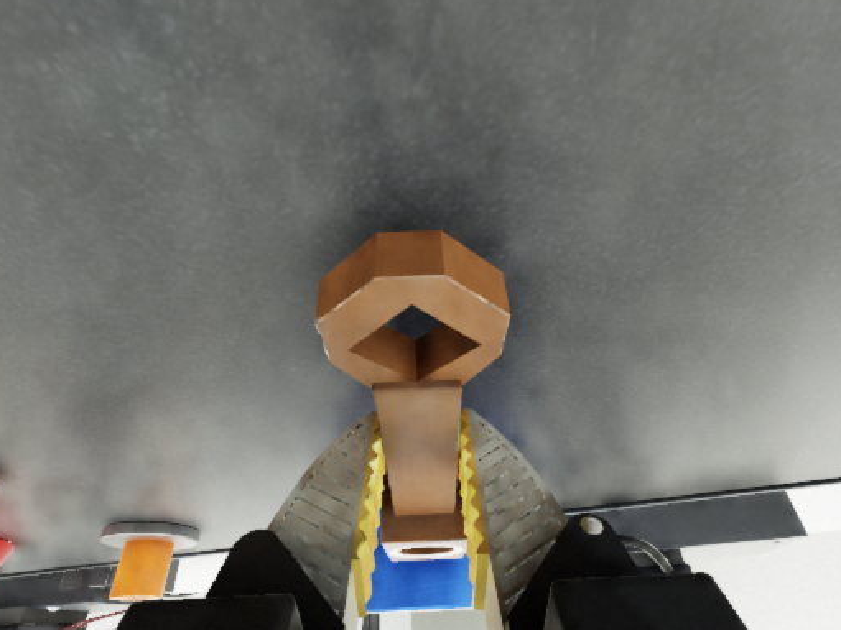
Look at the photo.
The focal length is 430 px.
how far is the holder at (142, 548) away from the gripper tips
(Unit: mm) Answer in JSON. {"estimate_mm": 254}
